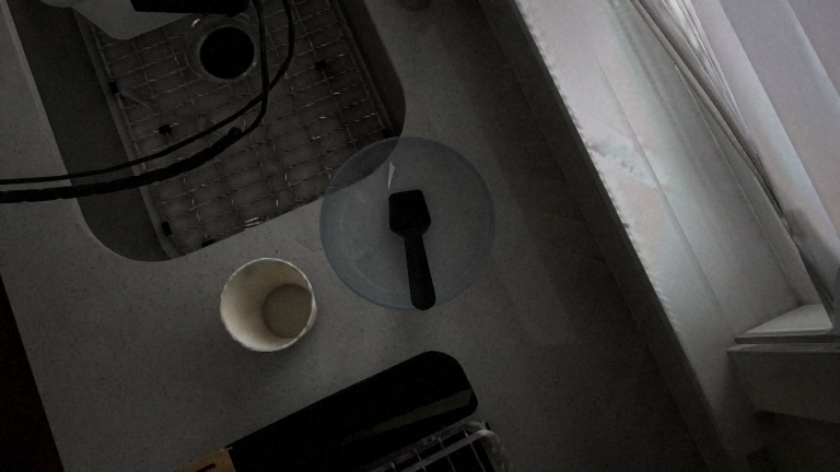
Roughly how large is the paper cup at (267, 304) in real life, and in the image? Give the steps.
True span ≈ 8.9 cm
Edges: (233, 339), (301, 271)
Span in the image = √((301 − 233)² + (339 − 271)²) = 96 px
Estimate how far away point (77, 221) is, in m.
0.73
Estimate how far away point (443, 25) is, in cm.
77.2
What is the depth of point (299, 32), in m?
1.03
